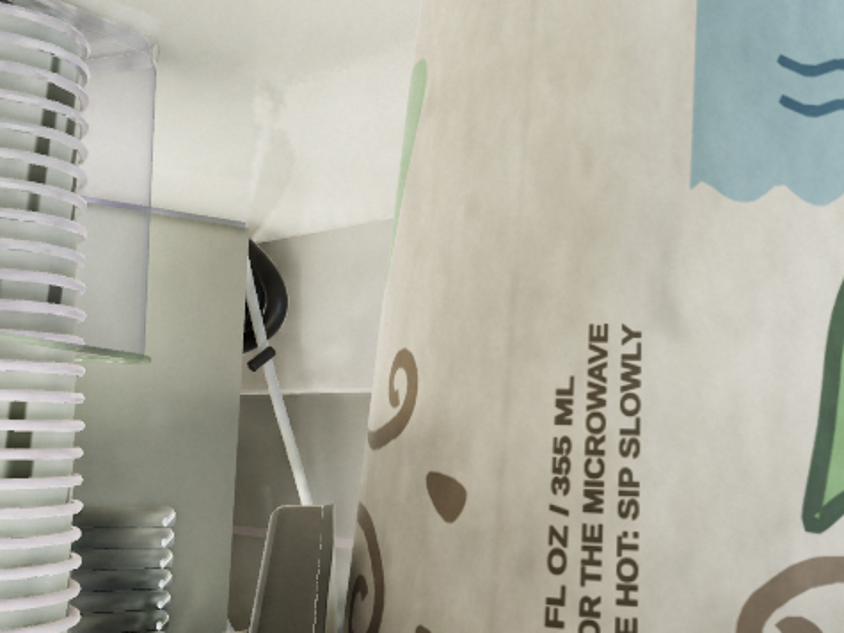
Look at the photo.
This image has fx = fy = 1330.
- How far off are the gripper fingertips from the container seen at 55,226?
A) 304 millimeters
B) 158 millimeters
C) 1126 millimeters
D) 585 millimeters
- A)
